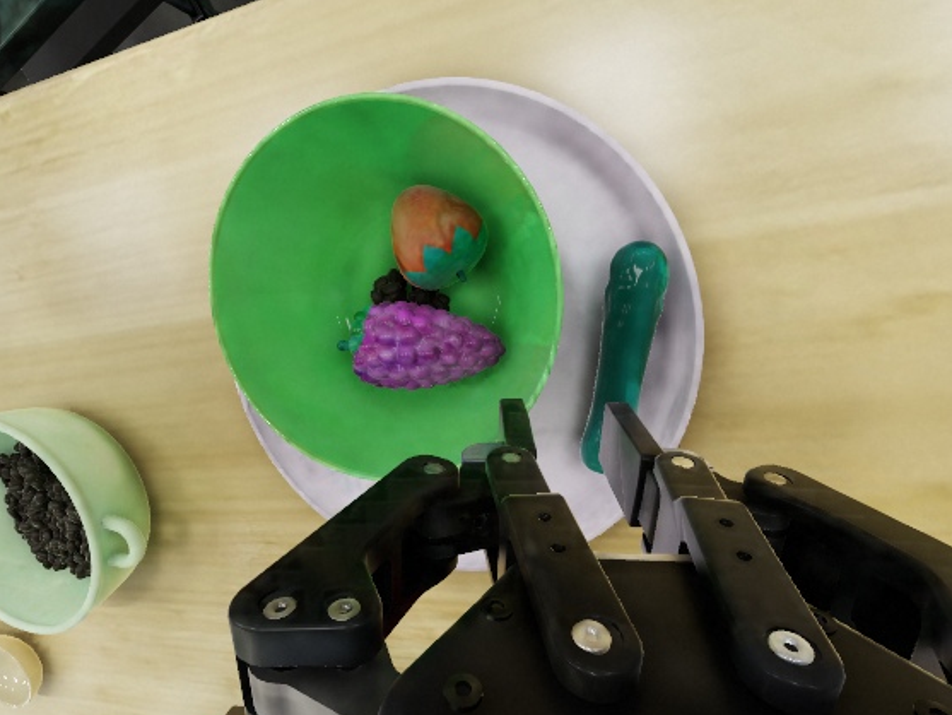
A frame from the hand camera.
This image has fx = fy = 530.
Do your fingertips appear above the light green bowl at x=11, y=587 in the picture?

Yes.

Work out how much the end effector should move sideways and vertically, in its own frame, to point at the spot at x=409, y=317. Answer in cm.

The sideways and vertical offset from the gripper's axis to the spot at x=409, y=317 is 5.8 cm left and 1.4 cm up.

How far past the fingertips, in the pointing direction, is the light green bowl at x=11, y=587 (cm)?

Roughly 14.1 cm.

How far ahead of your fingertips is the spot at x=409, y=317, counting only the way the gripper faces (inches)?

Roughly 3.4 in ahead of the tips.

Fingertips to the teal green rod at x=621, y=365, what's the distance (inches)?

The teal green rod at x=621, y=365 is 3.2 in away.

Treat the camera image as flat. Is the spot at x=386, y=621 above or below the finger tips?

In the camera image, the spot at x=386, y=621 is below the finger tips.

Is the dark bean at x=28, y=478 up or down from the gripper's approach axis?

To aim directly at the dark bean at x=28, y=478, the end effector must shift, in its own frame, down.

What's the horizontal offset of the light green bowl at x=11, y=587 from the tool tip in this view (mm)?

For the light green bowl at x=11, y=587: 364 mm left.

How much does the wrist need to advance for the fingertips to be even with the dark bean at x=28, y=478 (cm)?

Still 15.6 cm.

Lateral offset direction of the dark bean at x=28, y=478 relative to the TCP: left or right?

Easy: left.

